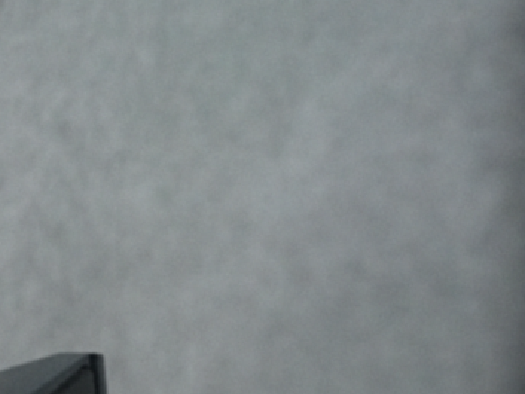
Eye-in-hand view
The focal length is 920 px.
Prompt: How far should I advance the hand so its fingertips are level with pixel (247,265)?
Response: 0.9 inches

Prompt: Pixel (247,265), left or right of the fingertips, and how much?
Response: 0.4 inches to the left

